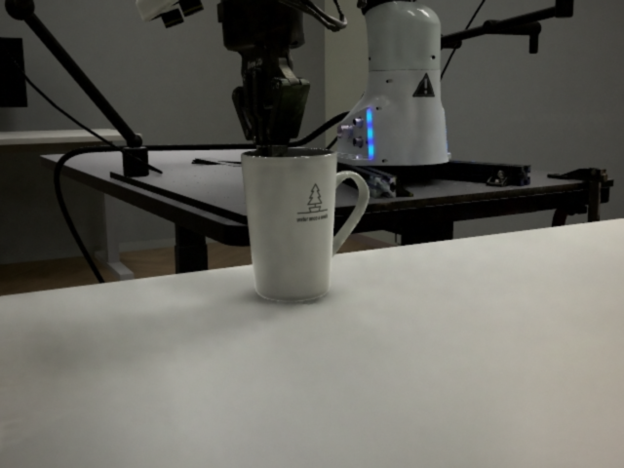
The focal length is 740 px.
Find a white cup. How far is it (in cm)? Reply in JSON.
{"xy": [287, 253], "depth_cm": 63.4}
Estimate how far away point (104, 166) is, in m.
1.584
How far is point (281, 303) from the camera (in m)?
0.647
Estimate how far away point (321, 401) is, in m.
0.445
